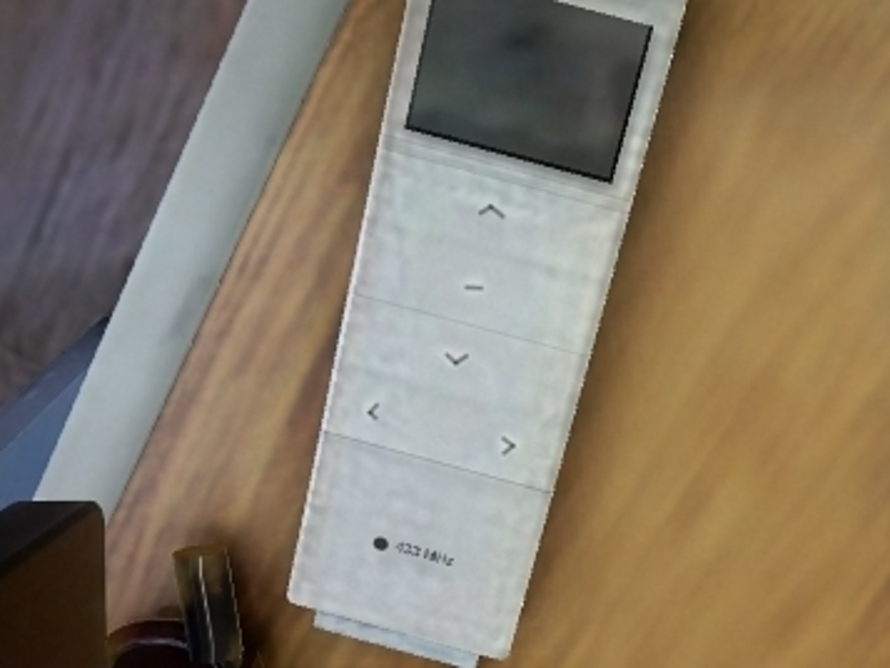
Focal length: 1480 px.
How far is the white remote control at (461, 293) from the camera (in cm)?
25.2
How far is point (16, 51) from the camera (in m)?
1.04
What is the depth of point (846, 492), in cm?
27.1
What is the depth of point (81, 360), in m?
1.04
